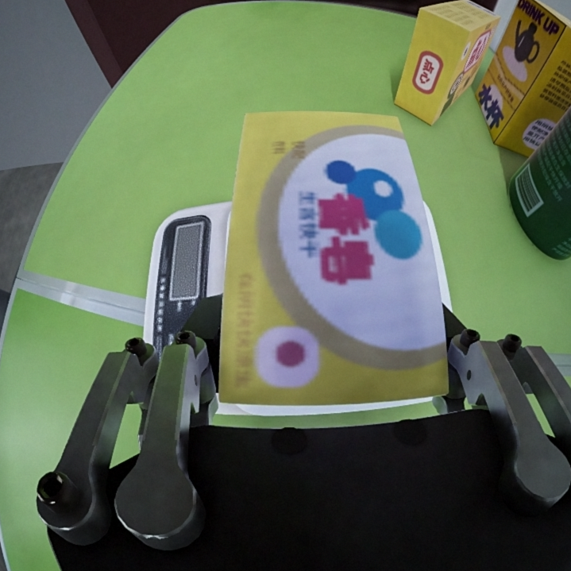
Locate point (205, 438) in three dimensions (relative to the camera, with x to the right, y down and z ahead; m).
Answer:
(-0.014, 0.026, 0.043)

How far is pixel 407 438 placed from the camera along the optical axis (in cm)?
4.0

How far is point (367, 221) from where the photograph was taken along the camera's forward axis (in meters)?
0.08

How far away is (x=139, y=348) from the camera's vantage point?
6.3 centimetres

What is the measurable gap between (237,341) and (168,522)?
0.154 ft

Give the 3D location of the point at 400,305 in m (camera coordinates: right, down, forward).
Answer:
(0.029, 0.005, 0.069)

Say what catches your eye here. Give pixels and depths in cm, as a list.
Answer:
- yellow snack box (456,37): 13.8 cm

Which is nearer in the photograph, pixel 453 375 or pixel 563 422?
pixel 563 422

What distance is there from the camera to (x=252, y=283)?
7.2 centimetres

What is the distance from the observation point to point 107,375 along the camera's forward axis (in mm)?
46

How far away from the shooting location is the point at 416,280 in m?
0.07

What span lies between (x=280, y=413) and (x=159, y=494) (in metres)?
0.12

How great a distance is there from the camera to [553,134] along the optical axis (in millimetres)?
134

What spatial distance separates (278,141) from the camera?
87mm

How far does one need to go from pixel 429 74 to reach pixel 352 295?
0.820 feet

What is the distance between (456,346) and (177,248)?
0.560 feet

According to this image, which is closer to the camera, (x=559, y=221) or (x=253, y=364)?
(x=253, y=364)

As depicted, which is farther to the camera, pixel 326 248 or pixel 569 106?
pixel 569 106
